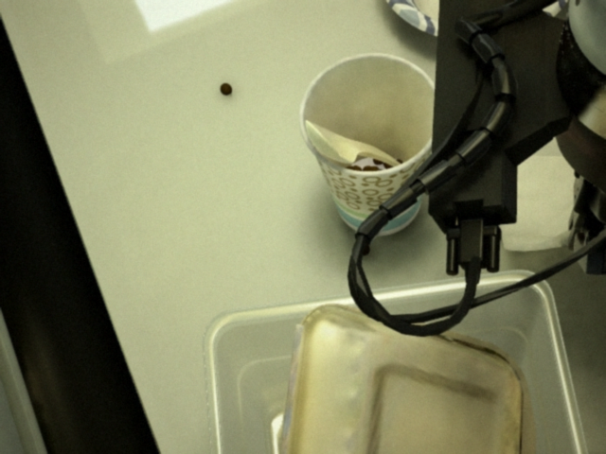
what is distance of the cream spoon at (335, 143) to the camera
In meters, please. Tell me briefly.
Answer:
About 0.746 m from the camera.
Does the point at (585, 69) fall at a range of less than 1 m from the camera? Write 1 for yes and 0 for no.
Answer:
1
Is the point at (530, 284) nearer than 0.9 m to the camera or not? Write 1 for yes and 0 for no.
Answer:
1
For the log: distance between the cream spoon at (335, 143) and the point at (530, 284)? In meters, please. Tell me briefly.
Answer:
About 0.226 m, straight-line.
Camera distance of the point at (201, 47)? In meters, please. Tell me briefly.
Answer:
Close to 0.916 m.
